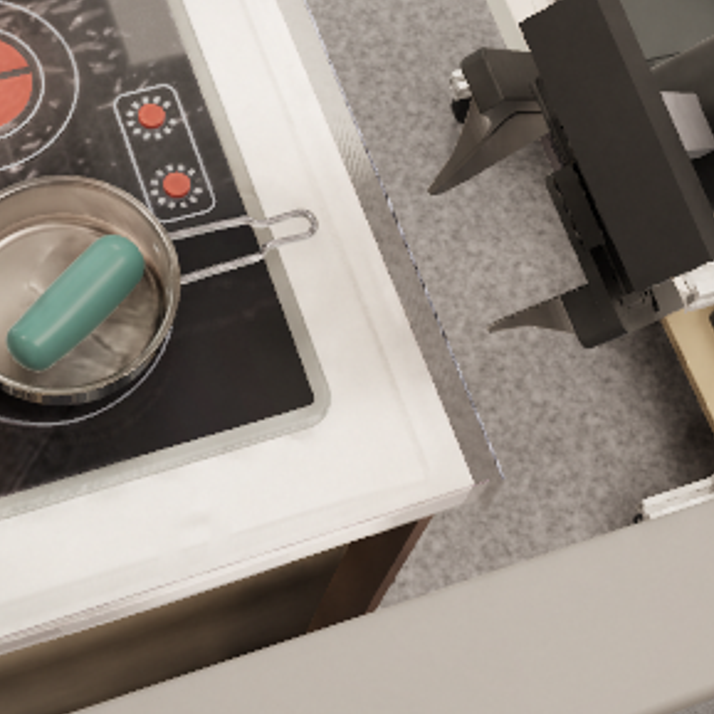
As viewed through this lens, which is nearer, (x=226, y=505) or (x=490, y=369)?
(x=226, y=505)

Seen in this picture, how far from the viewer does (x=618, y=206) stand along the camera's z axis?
1.460ft

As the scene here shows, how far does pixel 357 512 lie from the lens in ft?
2.000

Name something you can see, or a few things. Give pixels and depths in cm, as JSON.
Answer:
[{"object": "green cucumber", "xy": [35, 339], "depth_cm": 58.6}]

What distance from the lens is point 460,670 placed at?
33.3 centimetres

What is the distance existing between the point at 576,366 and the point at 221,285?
0.777m

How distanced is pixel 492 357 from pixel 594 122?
36.15 inches

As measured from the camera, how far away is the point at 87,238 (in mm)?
635

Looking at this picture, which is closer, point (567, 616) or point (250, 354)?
point (567, 616)

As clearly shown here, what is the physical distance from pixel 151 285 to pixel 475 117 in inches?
6.42

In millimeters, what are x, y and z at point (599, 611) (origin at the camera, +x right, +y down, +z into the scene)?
(56, 59, 343)

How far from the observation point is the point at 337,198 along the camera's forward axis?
66.6 cm

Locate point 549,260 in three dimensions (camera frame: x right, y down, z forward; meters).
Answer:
(0.184, -0.092, 1.407)

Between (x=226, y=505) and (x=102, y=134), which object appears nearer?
(x=226, y=505)

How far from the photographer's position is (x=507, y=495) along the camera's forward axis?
1308 mm

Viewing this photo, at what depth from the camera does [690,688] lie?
33.8 cm

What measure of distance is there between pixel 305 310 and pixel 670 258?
23.3 cm

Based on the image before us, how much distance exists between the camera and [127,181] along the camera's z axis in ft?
2.134
